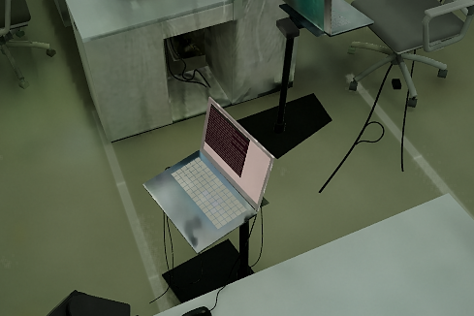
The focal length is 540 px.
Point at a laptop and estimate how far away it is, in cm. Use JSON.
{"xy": [185, 182], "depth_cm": 176.8}
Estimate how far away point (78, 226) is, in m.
2.796
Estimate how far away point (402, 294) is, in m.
1.677
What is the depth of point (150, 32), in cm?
267.8
